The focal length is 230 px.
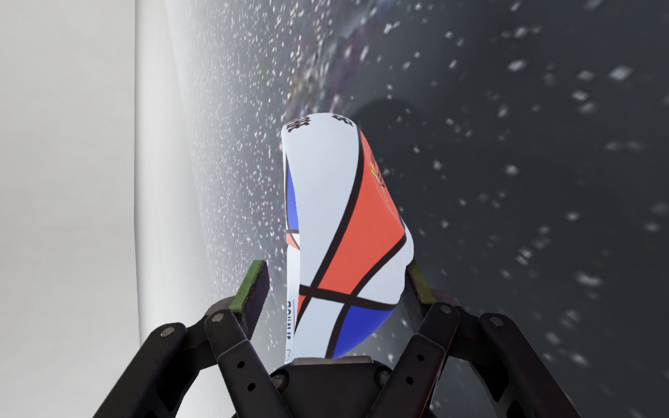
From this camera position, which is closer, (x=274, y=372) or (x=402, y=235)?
(x=274, y=372)

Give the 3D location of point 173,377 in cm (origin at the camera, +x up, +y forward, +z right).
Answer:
(-7.2, 9.7, -6.9)

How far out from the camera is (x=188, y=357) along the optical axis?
0.310 ft

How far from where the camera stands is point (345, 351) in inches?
4.26

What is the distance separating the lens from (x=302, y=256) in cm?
9.6

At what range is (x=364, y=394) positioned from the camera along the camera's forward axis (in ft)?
0.237

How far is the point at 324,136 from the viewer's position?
4.34 inches

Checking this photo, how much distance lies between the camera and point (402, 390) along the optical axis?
2.65 inches

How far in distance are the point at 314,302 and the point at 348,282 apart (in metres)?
0.017

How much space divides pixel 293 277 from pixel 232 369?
15.9 centimetres

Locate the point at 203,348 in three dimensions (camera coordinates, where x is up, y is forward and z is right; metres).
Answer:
(-0.059, 0.096, -0.055)

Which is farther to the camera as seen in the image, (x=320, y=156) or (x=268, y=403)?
(x=320, y=156)

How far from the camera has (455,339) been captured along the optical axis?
0.095 m

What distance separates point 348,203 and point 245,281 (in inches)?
2.86

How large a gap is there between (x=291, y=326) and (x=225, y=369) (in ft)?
0.357

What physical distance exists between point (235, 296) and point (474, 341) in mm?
110

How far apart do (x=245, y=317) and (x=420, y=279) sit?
0.295 ft

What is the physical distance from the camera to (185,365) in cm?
9.6

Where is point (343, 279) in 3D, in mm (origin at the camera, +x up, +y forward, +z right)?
(-30, 96, 4)

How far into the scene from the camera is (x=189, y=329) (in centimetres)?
10.1

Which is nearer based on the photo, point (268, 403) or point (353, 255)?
point (268, 403)
